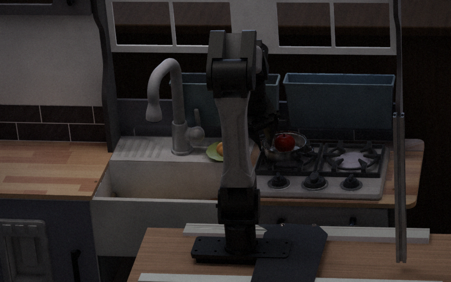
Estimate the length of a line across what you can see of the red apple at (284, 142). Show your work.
Real size ≈ 4.8 cm
Endpoints: (273, 142), (295, 142)
Apparent size = 295 - 273 = 22 px
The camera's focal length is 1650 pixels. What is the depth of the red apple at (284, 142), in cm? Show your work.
Depth = focal length · real size / apparent size = 1650 · 4.8 / 22 = 360.0 cm
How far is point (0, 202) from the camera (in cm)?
367.5
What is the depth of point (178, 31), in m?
3.841
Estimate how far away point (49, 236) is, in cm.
369.7
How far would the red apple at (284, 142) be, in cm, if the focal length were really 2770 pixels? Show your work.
Depth = focal length · real size / apparent size = 2770 · 4.8 / 22 = 604.4 cm
